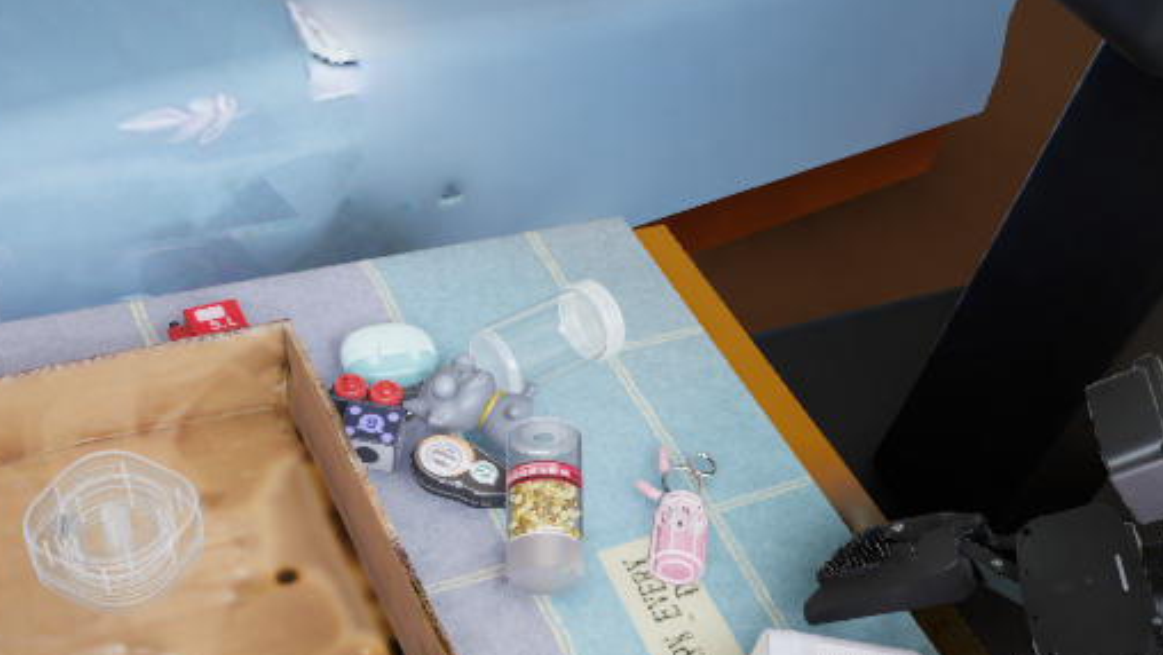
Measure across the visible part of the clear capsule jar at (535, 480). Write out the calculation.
Actual span ≈ 4.3 cm
Edges: (505, 480), (583, 480)
Span in pixels = 583 - 505 = 78 px
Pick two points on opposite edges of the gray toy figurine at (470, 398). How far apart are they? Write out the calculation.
Actual span ≈ 4.0 cm
Edges: (456, 432), (483, 371)
Span in pixels = √((483 - 456)² + (432 - 371)²) = 67 px
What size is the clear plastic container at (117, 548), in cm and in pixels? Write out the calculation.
Actual span ≈ 8.2 cm
Edges: (56, 592), (177, 471)
Span in pixels = √((177 - 56)² + (592 - 471)²) = 171 px
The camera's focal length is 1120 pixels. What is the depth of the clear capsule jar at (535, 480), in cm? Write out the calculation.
Depth = focal length × actual span / span in pixels = 1120 × 4.3 / 78 = 61.7 cm
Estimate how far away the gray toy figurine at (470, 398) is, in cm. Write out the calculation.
Depth = focal length × actual span / span in pixels = 1120 × 4.0 / 67 = 66.9 cm
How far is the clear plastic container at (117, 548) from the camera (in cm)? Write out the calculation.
Depth = focal length × actual span / span in pixels = 1120 × 8.2 / 171 = 53.7 cm
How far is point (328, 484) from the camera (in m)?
0.63
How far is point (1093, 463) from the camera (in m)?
1.03
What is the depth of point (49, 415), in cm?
59.7
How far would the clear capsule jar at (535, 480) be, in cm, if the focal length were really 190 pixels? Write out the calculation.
Depth = focal length × actual span / span in pixels = 190 × 4.3 / 78 = 10.5 cm
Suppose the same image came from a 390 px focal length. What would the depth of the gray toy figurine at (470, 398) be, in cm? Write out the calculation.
Depth = focal length × actual span / span in pixels = 390 × 4.0 / 67 = 23.3 cm
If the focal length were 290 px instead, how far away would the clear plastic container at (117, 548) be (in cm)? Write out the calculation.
Depth = focal length × actual span / span in pixels = 290 × 8.2 / 171 = 13.9 cm
